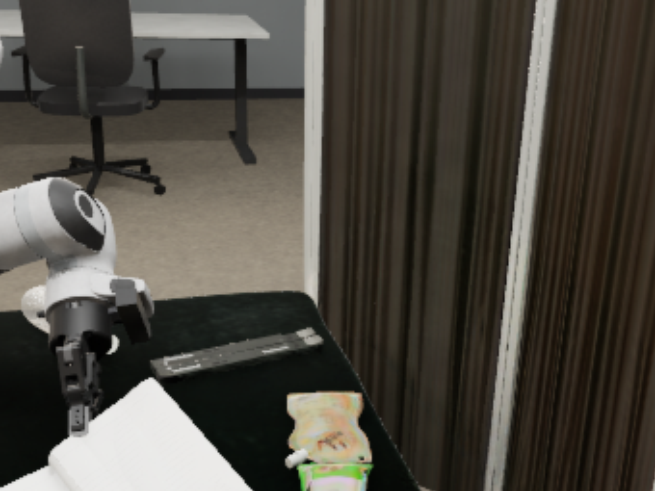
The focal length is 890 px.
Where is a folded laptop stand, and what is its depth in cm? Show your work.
Location: (234, 351)
Edges: (153, 373), (321, 338)
Apparent span = √((321 - 153)² + (373 - 338)²) = 172 px
Physical span ≈ 28.0 cm
Depth = focal length × physical span / apparent span = 890 × 28.0 / 172 = 144.9 cm
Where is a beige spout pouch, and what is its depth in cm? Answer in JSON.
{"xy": [324, 434], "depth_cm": 123.2}
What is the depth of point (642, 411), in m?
1.44
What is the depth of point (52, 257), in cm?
113.0
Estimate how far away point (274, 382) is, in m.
1.40
